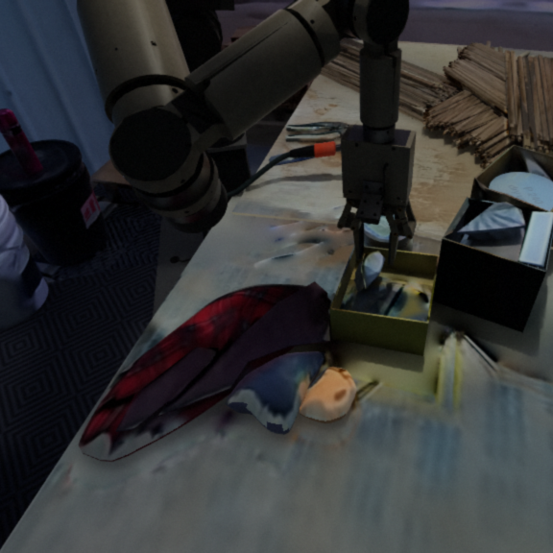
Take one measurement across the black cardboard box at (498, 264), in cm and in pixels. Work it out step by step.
True size: about 13.5 cm
Edges: (439, 254), (545, 273)
Apparent size = sqrt((545 - 439)^2 + (273 - 254)^2) = 108 px
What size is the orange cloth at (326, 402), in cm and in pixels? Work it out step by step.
True size: about 7.6 cm
Edges: (318, 422), (342, 368)
Apparent size = sqrt((342 - 318)^2 + (422 - 368)^2) = 59 px
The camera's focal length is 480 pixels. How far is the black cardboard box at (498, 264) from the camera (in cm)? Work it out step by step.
Distance from the camera = focal length * true size / apparent size = 480 * 13.5 / 108 = 60.0 cm
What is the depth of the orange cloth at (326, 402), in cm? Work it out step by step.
Distance from the camera = focal length * true size / apparent size = 480 * 7.6 / 59 = 61.8 cm
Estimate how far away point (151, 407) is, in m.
0.568
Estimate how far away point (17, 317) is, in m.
1.681
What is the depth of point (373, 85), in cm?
49.0
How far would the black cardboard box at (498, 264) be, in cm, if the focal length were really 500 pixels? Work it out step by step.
Distance from the camera = focal length * true size / apparent size = 500 * 13.5 / 108 = 62.5 cm
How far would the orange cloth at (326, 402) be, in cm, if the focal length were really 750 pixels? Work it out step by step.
Distance from the camera = focal length * true size / apparent size = 750 * 7.6 / 59 = 96.6 cm
